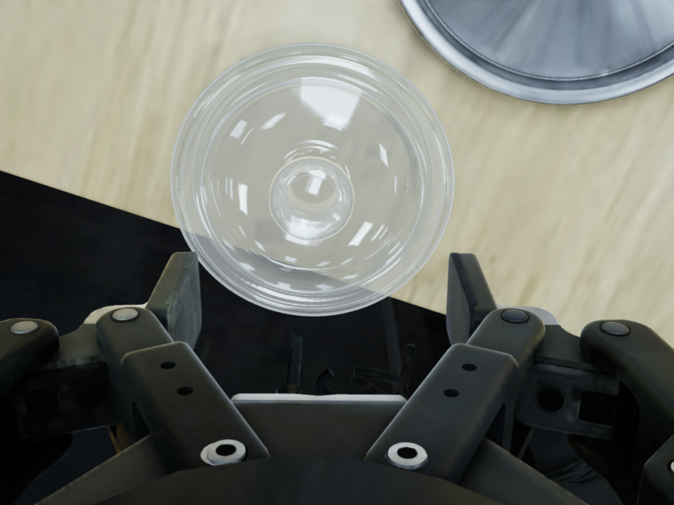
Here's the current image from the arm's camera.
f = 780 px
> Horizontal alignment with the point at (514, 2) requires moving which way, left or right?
right
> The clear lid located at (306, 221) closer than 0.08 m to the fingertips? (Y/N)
Y
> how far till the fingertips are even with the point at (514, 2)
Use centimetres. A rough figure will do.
5
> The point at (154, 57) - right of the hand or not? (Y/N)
N
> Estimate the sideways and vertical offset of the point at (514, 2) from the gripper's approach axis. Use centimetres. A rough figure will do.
right: 6, up: 7
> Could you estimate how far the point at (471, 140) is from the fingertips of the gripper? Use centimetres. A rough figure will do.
8
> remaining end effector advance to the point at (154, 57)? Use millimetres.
60
